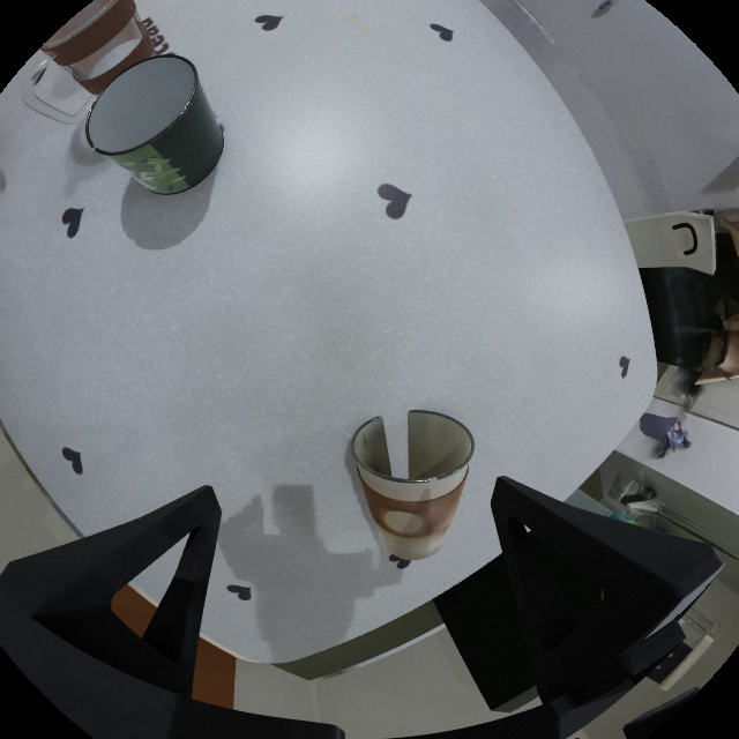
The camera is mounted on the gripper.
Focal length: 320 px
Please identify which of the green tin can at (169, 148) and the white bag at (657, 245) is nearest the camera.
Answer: the green tin can
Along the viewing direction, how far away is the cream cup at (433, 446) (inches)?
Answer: about 9.6in
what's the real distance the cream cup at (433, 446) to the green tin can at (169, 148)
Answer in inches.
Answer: about 10.8in
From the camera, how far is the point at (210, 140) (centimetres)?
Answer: about 15.0cm
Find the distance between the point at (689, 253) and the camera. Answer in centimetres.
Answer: about 46.5cm
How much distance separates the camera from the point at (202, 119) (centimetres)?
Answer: about 12.6cm
